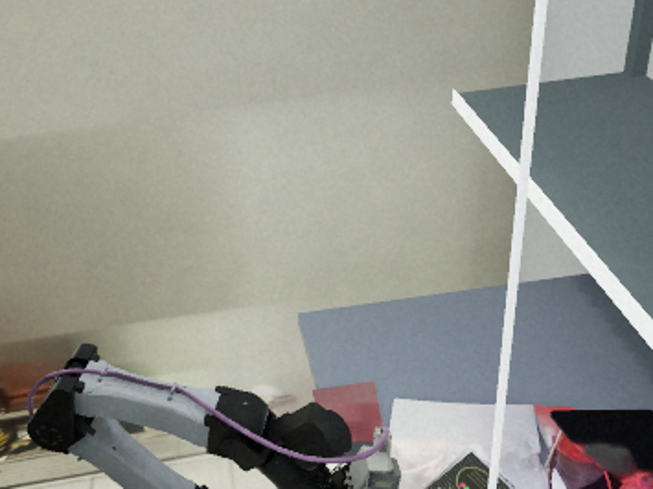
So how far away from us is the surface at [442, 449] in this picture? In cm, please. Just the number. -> 141
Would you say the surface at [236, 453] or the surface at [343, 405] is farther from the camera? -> surface at [343, 405]
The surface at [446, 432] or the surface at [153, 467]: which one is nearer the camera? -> surface at [153, 467]
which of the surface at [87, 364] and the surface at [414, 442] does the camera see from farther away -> surface at [414, 442]
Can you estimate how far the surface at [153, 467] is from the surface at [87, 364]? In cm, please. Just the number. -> 19
